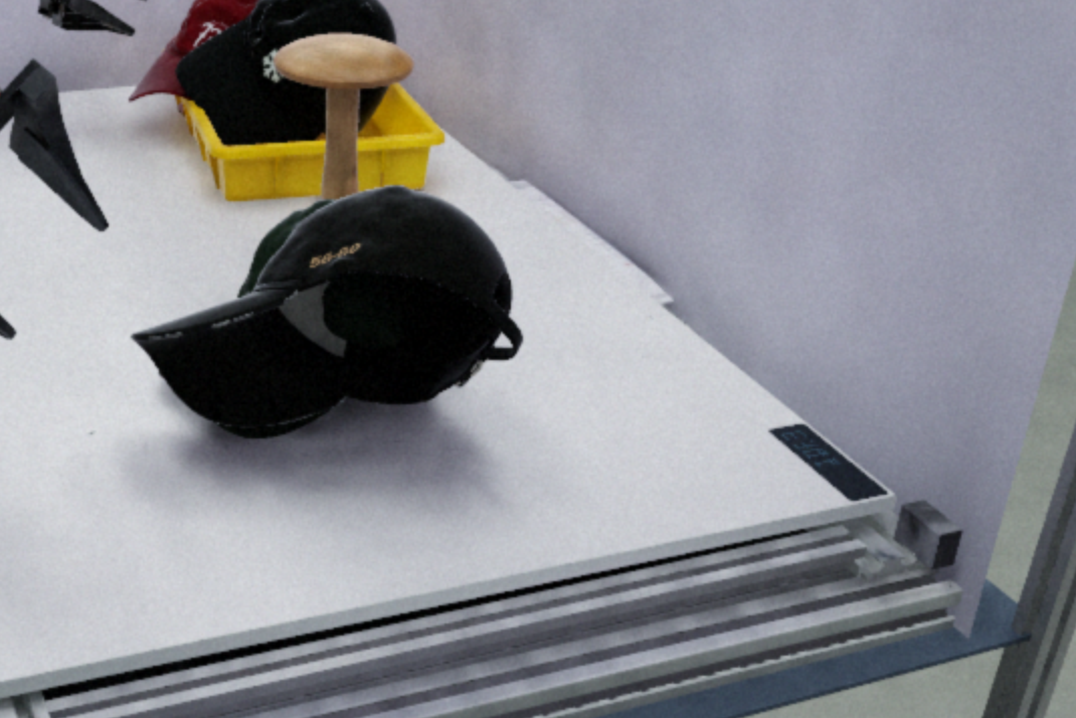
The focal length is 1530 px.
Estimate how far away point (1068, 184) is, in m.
0.95
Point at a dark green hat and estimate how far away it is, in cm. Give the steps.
Location: (363, 310)
Endpoints: (324, 310), (404, 310)
Apparent size = 404 - 324 = 80 px
Real size ≈ 6.2 cm
Depth = focal length × real size / apparent size = 1530 × 6.2 / 80 = 118.6 cm
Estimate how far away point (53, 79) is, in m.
0.85
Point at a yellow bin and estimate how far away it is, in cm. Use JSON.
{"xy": [238, 175], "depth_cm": 157.4}
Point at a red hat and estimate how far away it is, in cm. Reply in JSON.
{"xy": [204, 27], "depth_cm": 173.7}
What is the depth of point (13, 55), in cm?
191.8
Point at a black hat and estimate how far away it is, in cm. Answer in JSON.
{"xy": [453, 312], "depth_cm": 116.1}
